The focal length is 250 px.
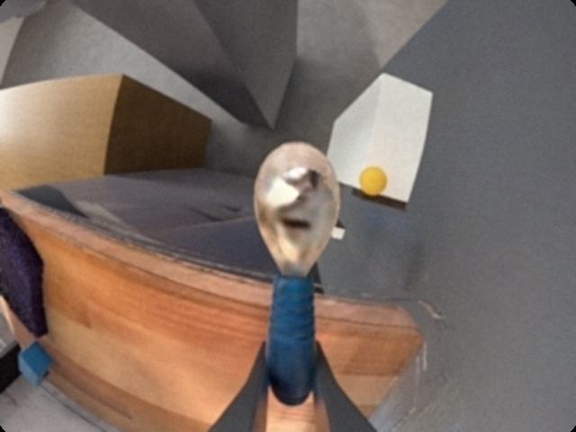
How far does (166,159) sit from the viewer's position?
54.9 cm

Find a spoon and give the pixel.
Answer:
(292,203)

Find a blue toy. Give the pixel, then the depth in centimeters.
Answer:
(49, 357), 13.6 centimeters

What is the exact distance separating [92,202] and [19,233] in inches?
3.68

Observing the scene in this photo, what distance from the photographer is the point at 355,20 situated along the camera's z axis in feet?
2.292

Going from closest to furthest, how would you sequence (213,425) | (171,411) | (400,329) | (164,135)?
(213,425)
(400,329)
(171,411)
(164,135)

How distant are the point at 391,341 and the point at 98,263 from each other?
6.85 inches

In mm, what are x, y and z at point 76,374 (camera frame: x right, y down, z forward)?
(-208, 157, 140)

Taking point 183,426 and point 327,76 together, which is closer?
point 183,426

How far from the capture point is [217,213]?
0.903ft

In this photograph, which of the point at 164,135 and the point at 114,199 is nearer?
the point at 114,199

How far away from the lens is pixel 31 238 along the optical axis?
0.111m

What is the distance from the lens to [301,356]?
8.8cm

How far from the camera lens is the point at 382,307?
0.439 feet

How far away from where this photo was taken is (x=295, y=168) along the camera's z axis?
93 millimetres

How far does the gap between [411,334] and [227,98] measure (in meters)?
0.480

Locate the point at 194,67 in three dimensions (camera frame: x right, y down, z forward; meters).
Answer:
(-0.125, -0.199, 0.271)

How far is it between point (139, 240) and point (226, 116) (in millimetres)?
743

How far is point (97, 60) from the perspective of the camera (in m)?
0.727
